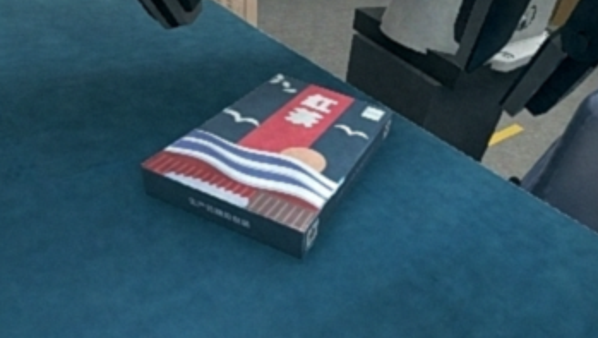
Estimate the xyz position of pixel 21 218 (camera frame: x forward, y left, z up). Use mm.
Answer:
(215, 132, -27)

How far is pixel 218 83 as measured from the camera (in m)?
0.35

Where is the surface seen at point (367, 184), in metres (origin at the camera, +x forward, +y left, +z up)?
(0.259, -0.046, -0.012)

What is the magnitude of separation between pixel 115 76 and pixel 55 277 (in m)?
0.20

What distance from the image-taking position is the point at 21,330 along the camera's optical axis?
0.17m

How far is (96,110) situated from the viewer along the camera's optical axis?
0.994 feet

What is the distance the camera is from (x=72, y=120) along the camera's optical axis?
29.0cm

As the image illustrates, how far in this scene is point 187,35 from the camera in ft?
1.42

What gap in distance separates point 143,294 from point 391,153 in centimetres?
18.4

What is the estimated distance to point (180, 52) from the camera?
0.40 metres

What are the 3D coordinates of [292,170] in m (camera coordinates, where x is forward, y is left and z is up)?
(0.230, 0.001, -0.004)

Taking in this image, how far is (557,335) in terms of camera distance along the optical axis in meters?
0.17

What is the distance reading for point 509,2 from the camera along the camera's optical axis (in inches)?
4.84

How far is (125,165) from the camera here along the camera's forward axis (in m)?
0.26
